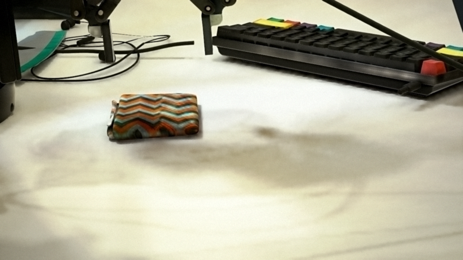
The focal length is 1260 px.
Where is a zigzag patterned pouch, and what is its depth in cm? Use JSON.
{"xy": [166, 114], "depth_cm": 117.7}
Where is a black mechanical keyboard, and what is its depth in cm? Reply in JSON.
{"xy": [398, 62], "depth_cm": 122.0}
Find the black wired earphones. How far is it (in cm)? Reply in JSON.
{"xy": [52, 80], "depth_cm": 134.2}
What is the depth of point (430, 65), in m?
1.197
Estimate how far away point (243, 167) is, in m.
1.074
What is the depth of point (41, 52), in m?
1.420
